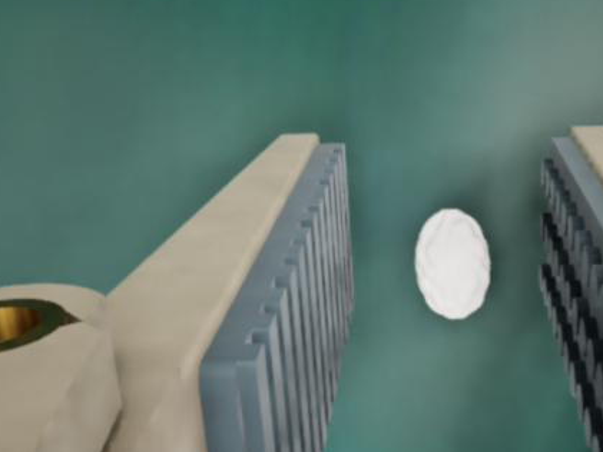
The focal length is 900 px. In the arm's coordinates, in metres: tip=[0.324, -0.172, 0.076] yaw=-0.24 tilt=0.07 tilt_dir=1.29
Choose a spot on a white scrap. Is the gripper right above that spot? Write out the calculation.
White scrap: at (450, 279)
Where the gripper would land: (443, 201)
Offset right in the image ~ 0.001 m
Offset up in the image ~ -0.009 m
Image right, in the arm's axes = (cos(yaw), sin(yaw)) = (cos(-0.24), sin(-0.24)) = (0.971, -0.238)
Image up, in the arm's axes = (-sin(yaw), cos(yaw)) = (0.238, 0.971)
Move = offset right * image right + offset up * image up = 0.001 * (0.971, -0.238) + (-0.009) * (0.238, 0.971) = (-0.001, -0.009) m
Target = tip + move = (0.324, -0.172) + (-0.001, -0.009) = (0.323, -0.181) m
Distance to move = sqrt((-0.001)**2 + (-0.009)**2) = 0.009 m
Lined up (within 0.02 m)? 0.009 < 0.02, so yes
